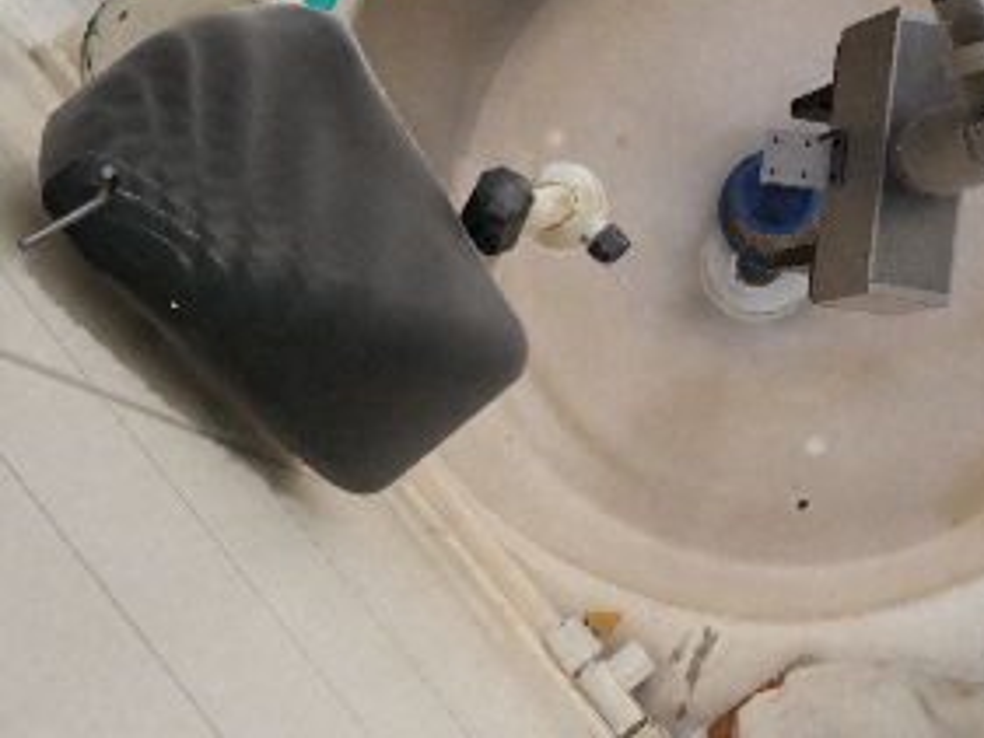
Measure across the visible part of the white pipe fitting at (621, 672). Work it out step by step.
Physical span ≈ 3.5 cm
Endpoints: (588, 700), (644, 654)
Apparent span = √((644 − 588)² + (700 − 654)²) = 72 px
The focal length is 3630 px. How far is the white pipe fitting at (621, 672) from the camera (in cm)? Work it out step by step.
Distance from the camera = focal length × physical span / apparent span = 3630 × 3.5 / 72 = 176.5 cm
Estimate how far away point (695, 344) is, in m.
2.020
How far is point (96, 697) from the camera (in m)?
0.795
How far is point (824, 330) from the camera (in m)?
2.025
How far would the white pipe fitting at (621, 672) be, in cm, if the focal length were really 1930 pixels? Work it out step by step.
Distance from the camera = focal length × physical span / apparent span = 1930 × 3.5 / 72 = 93.8 cm
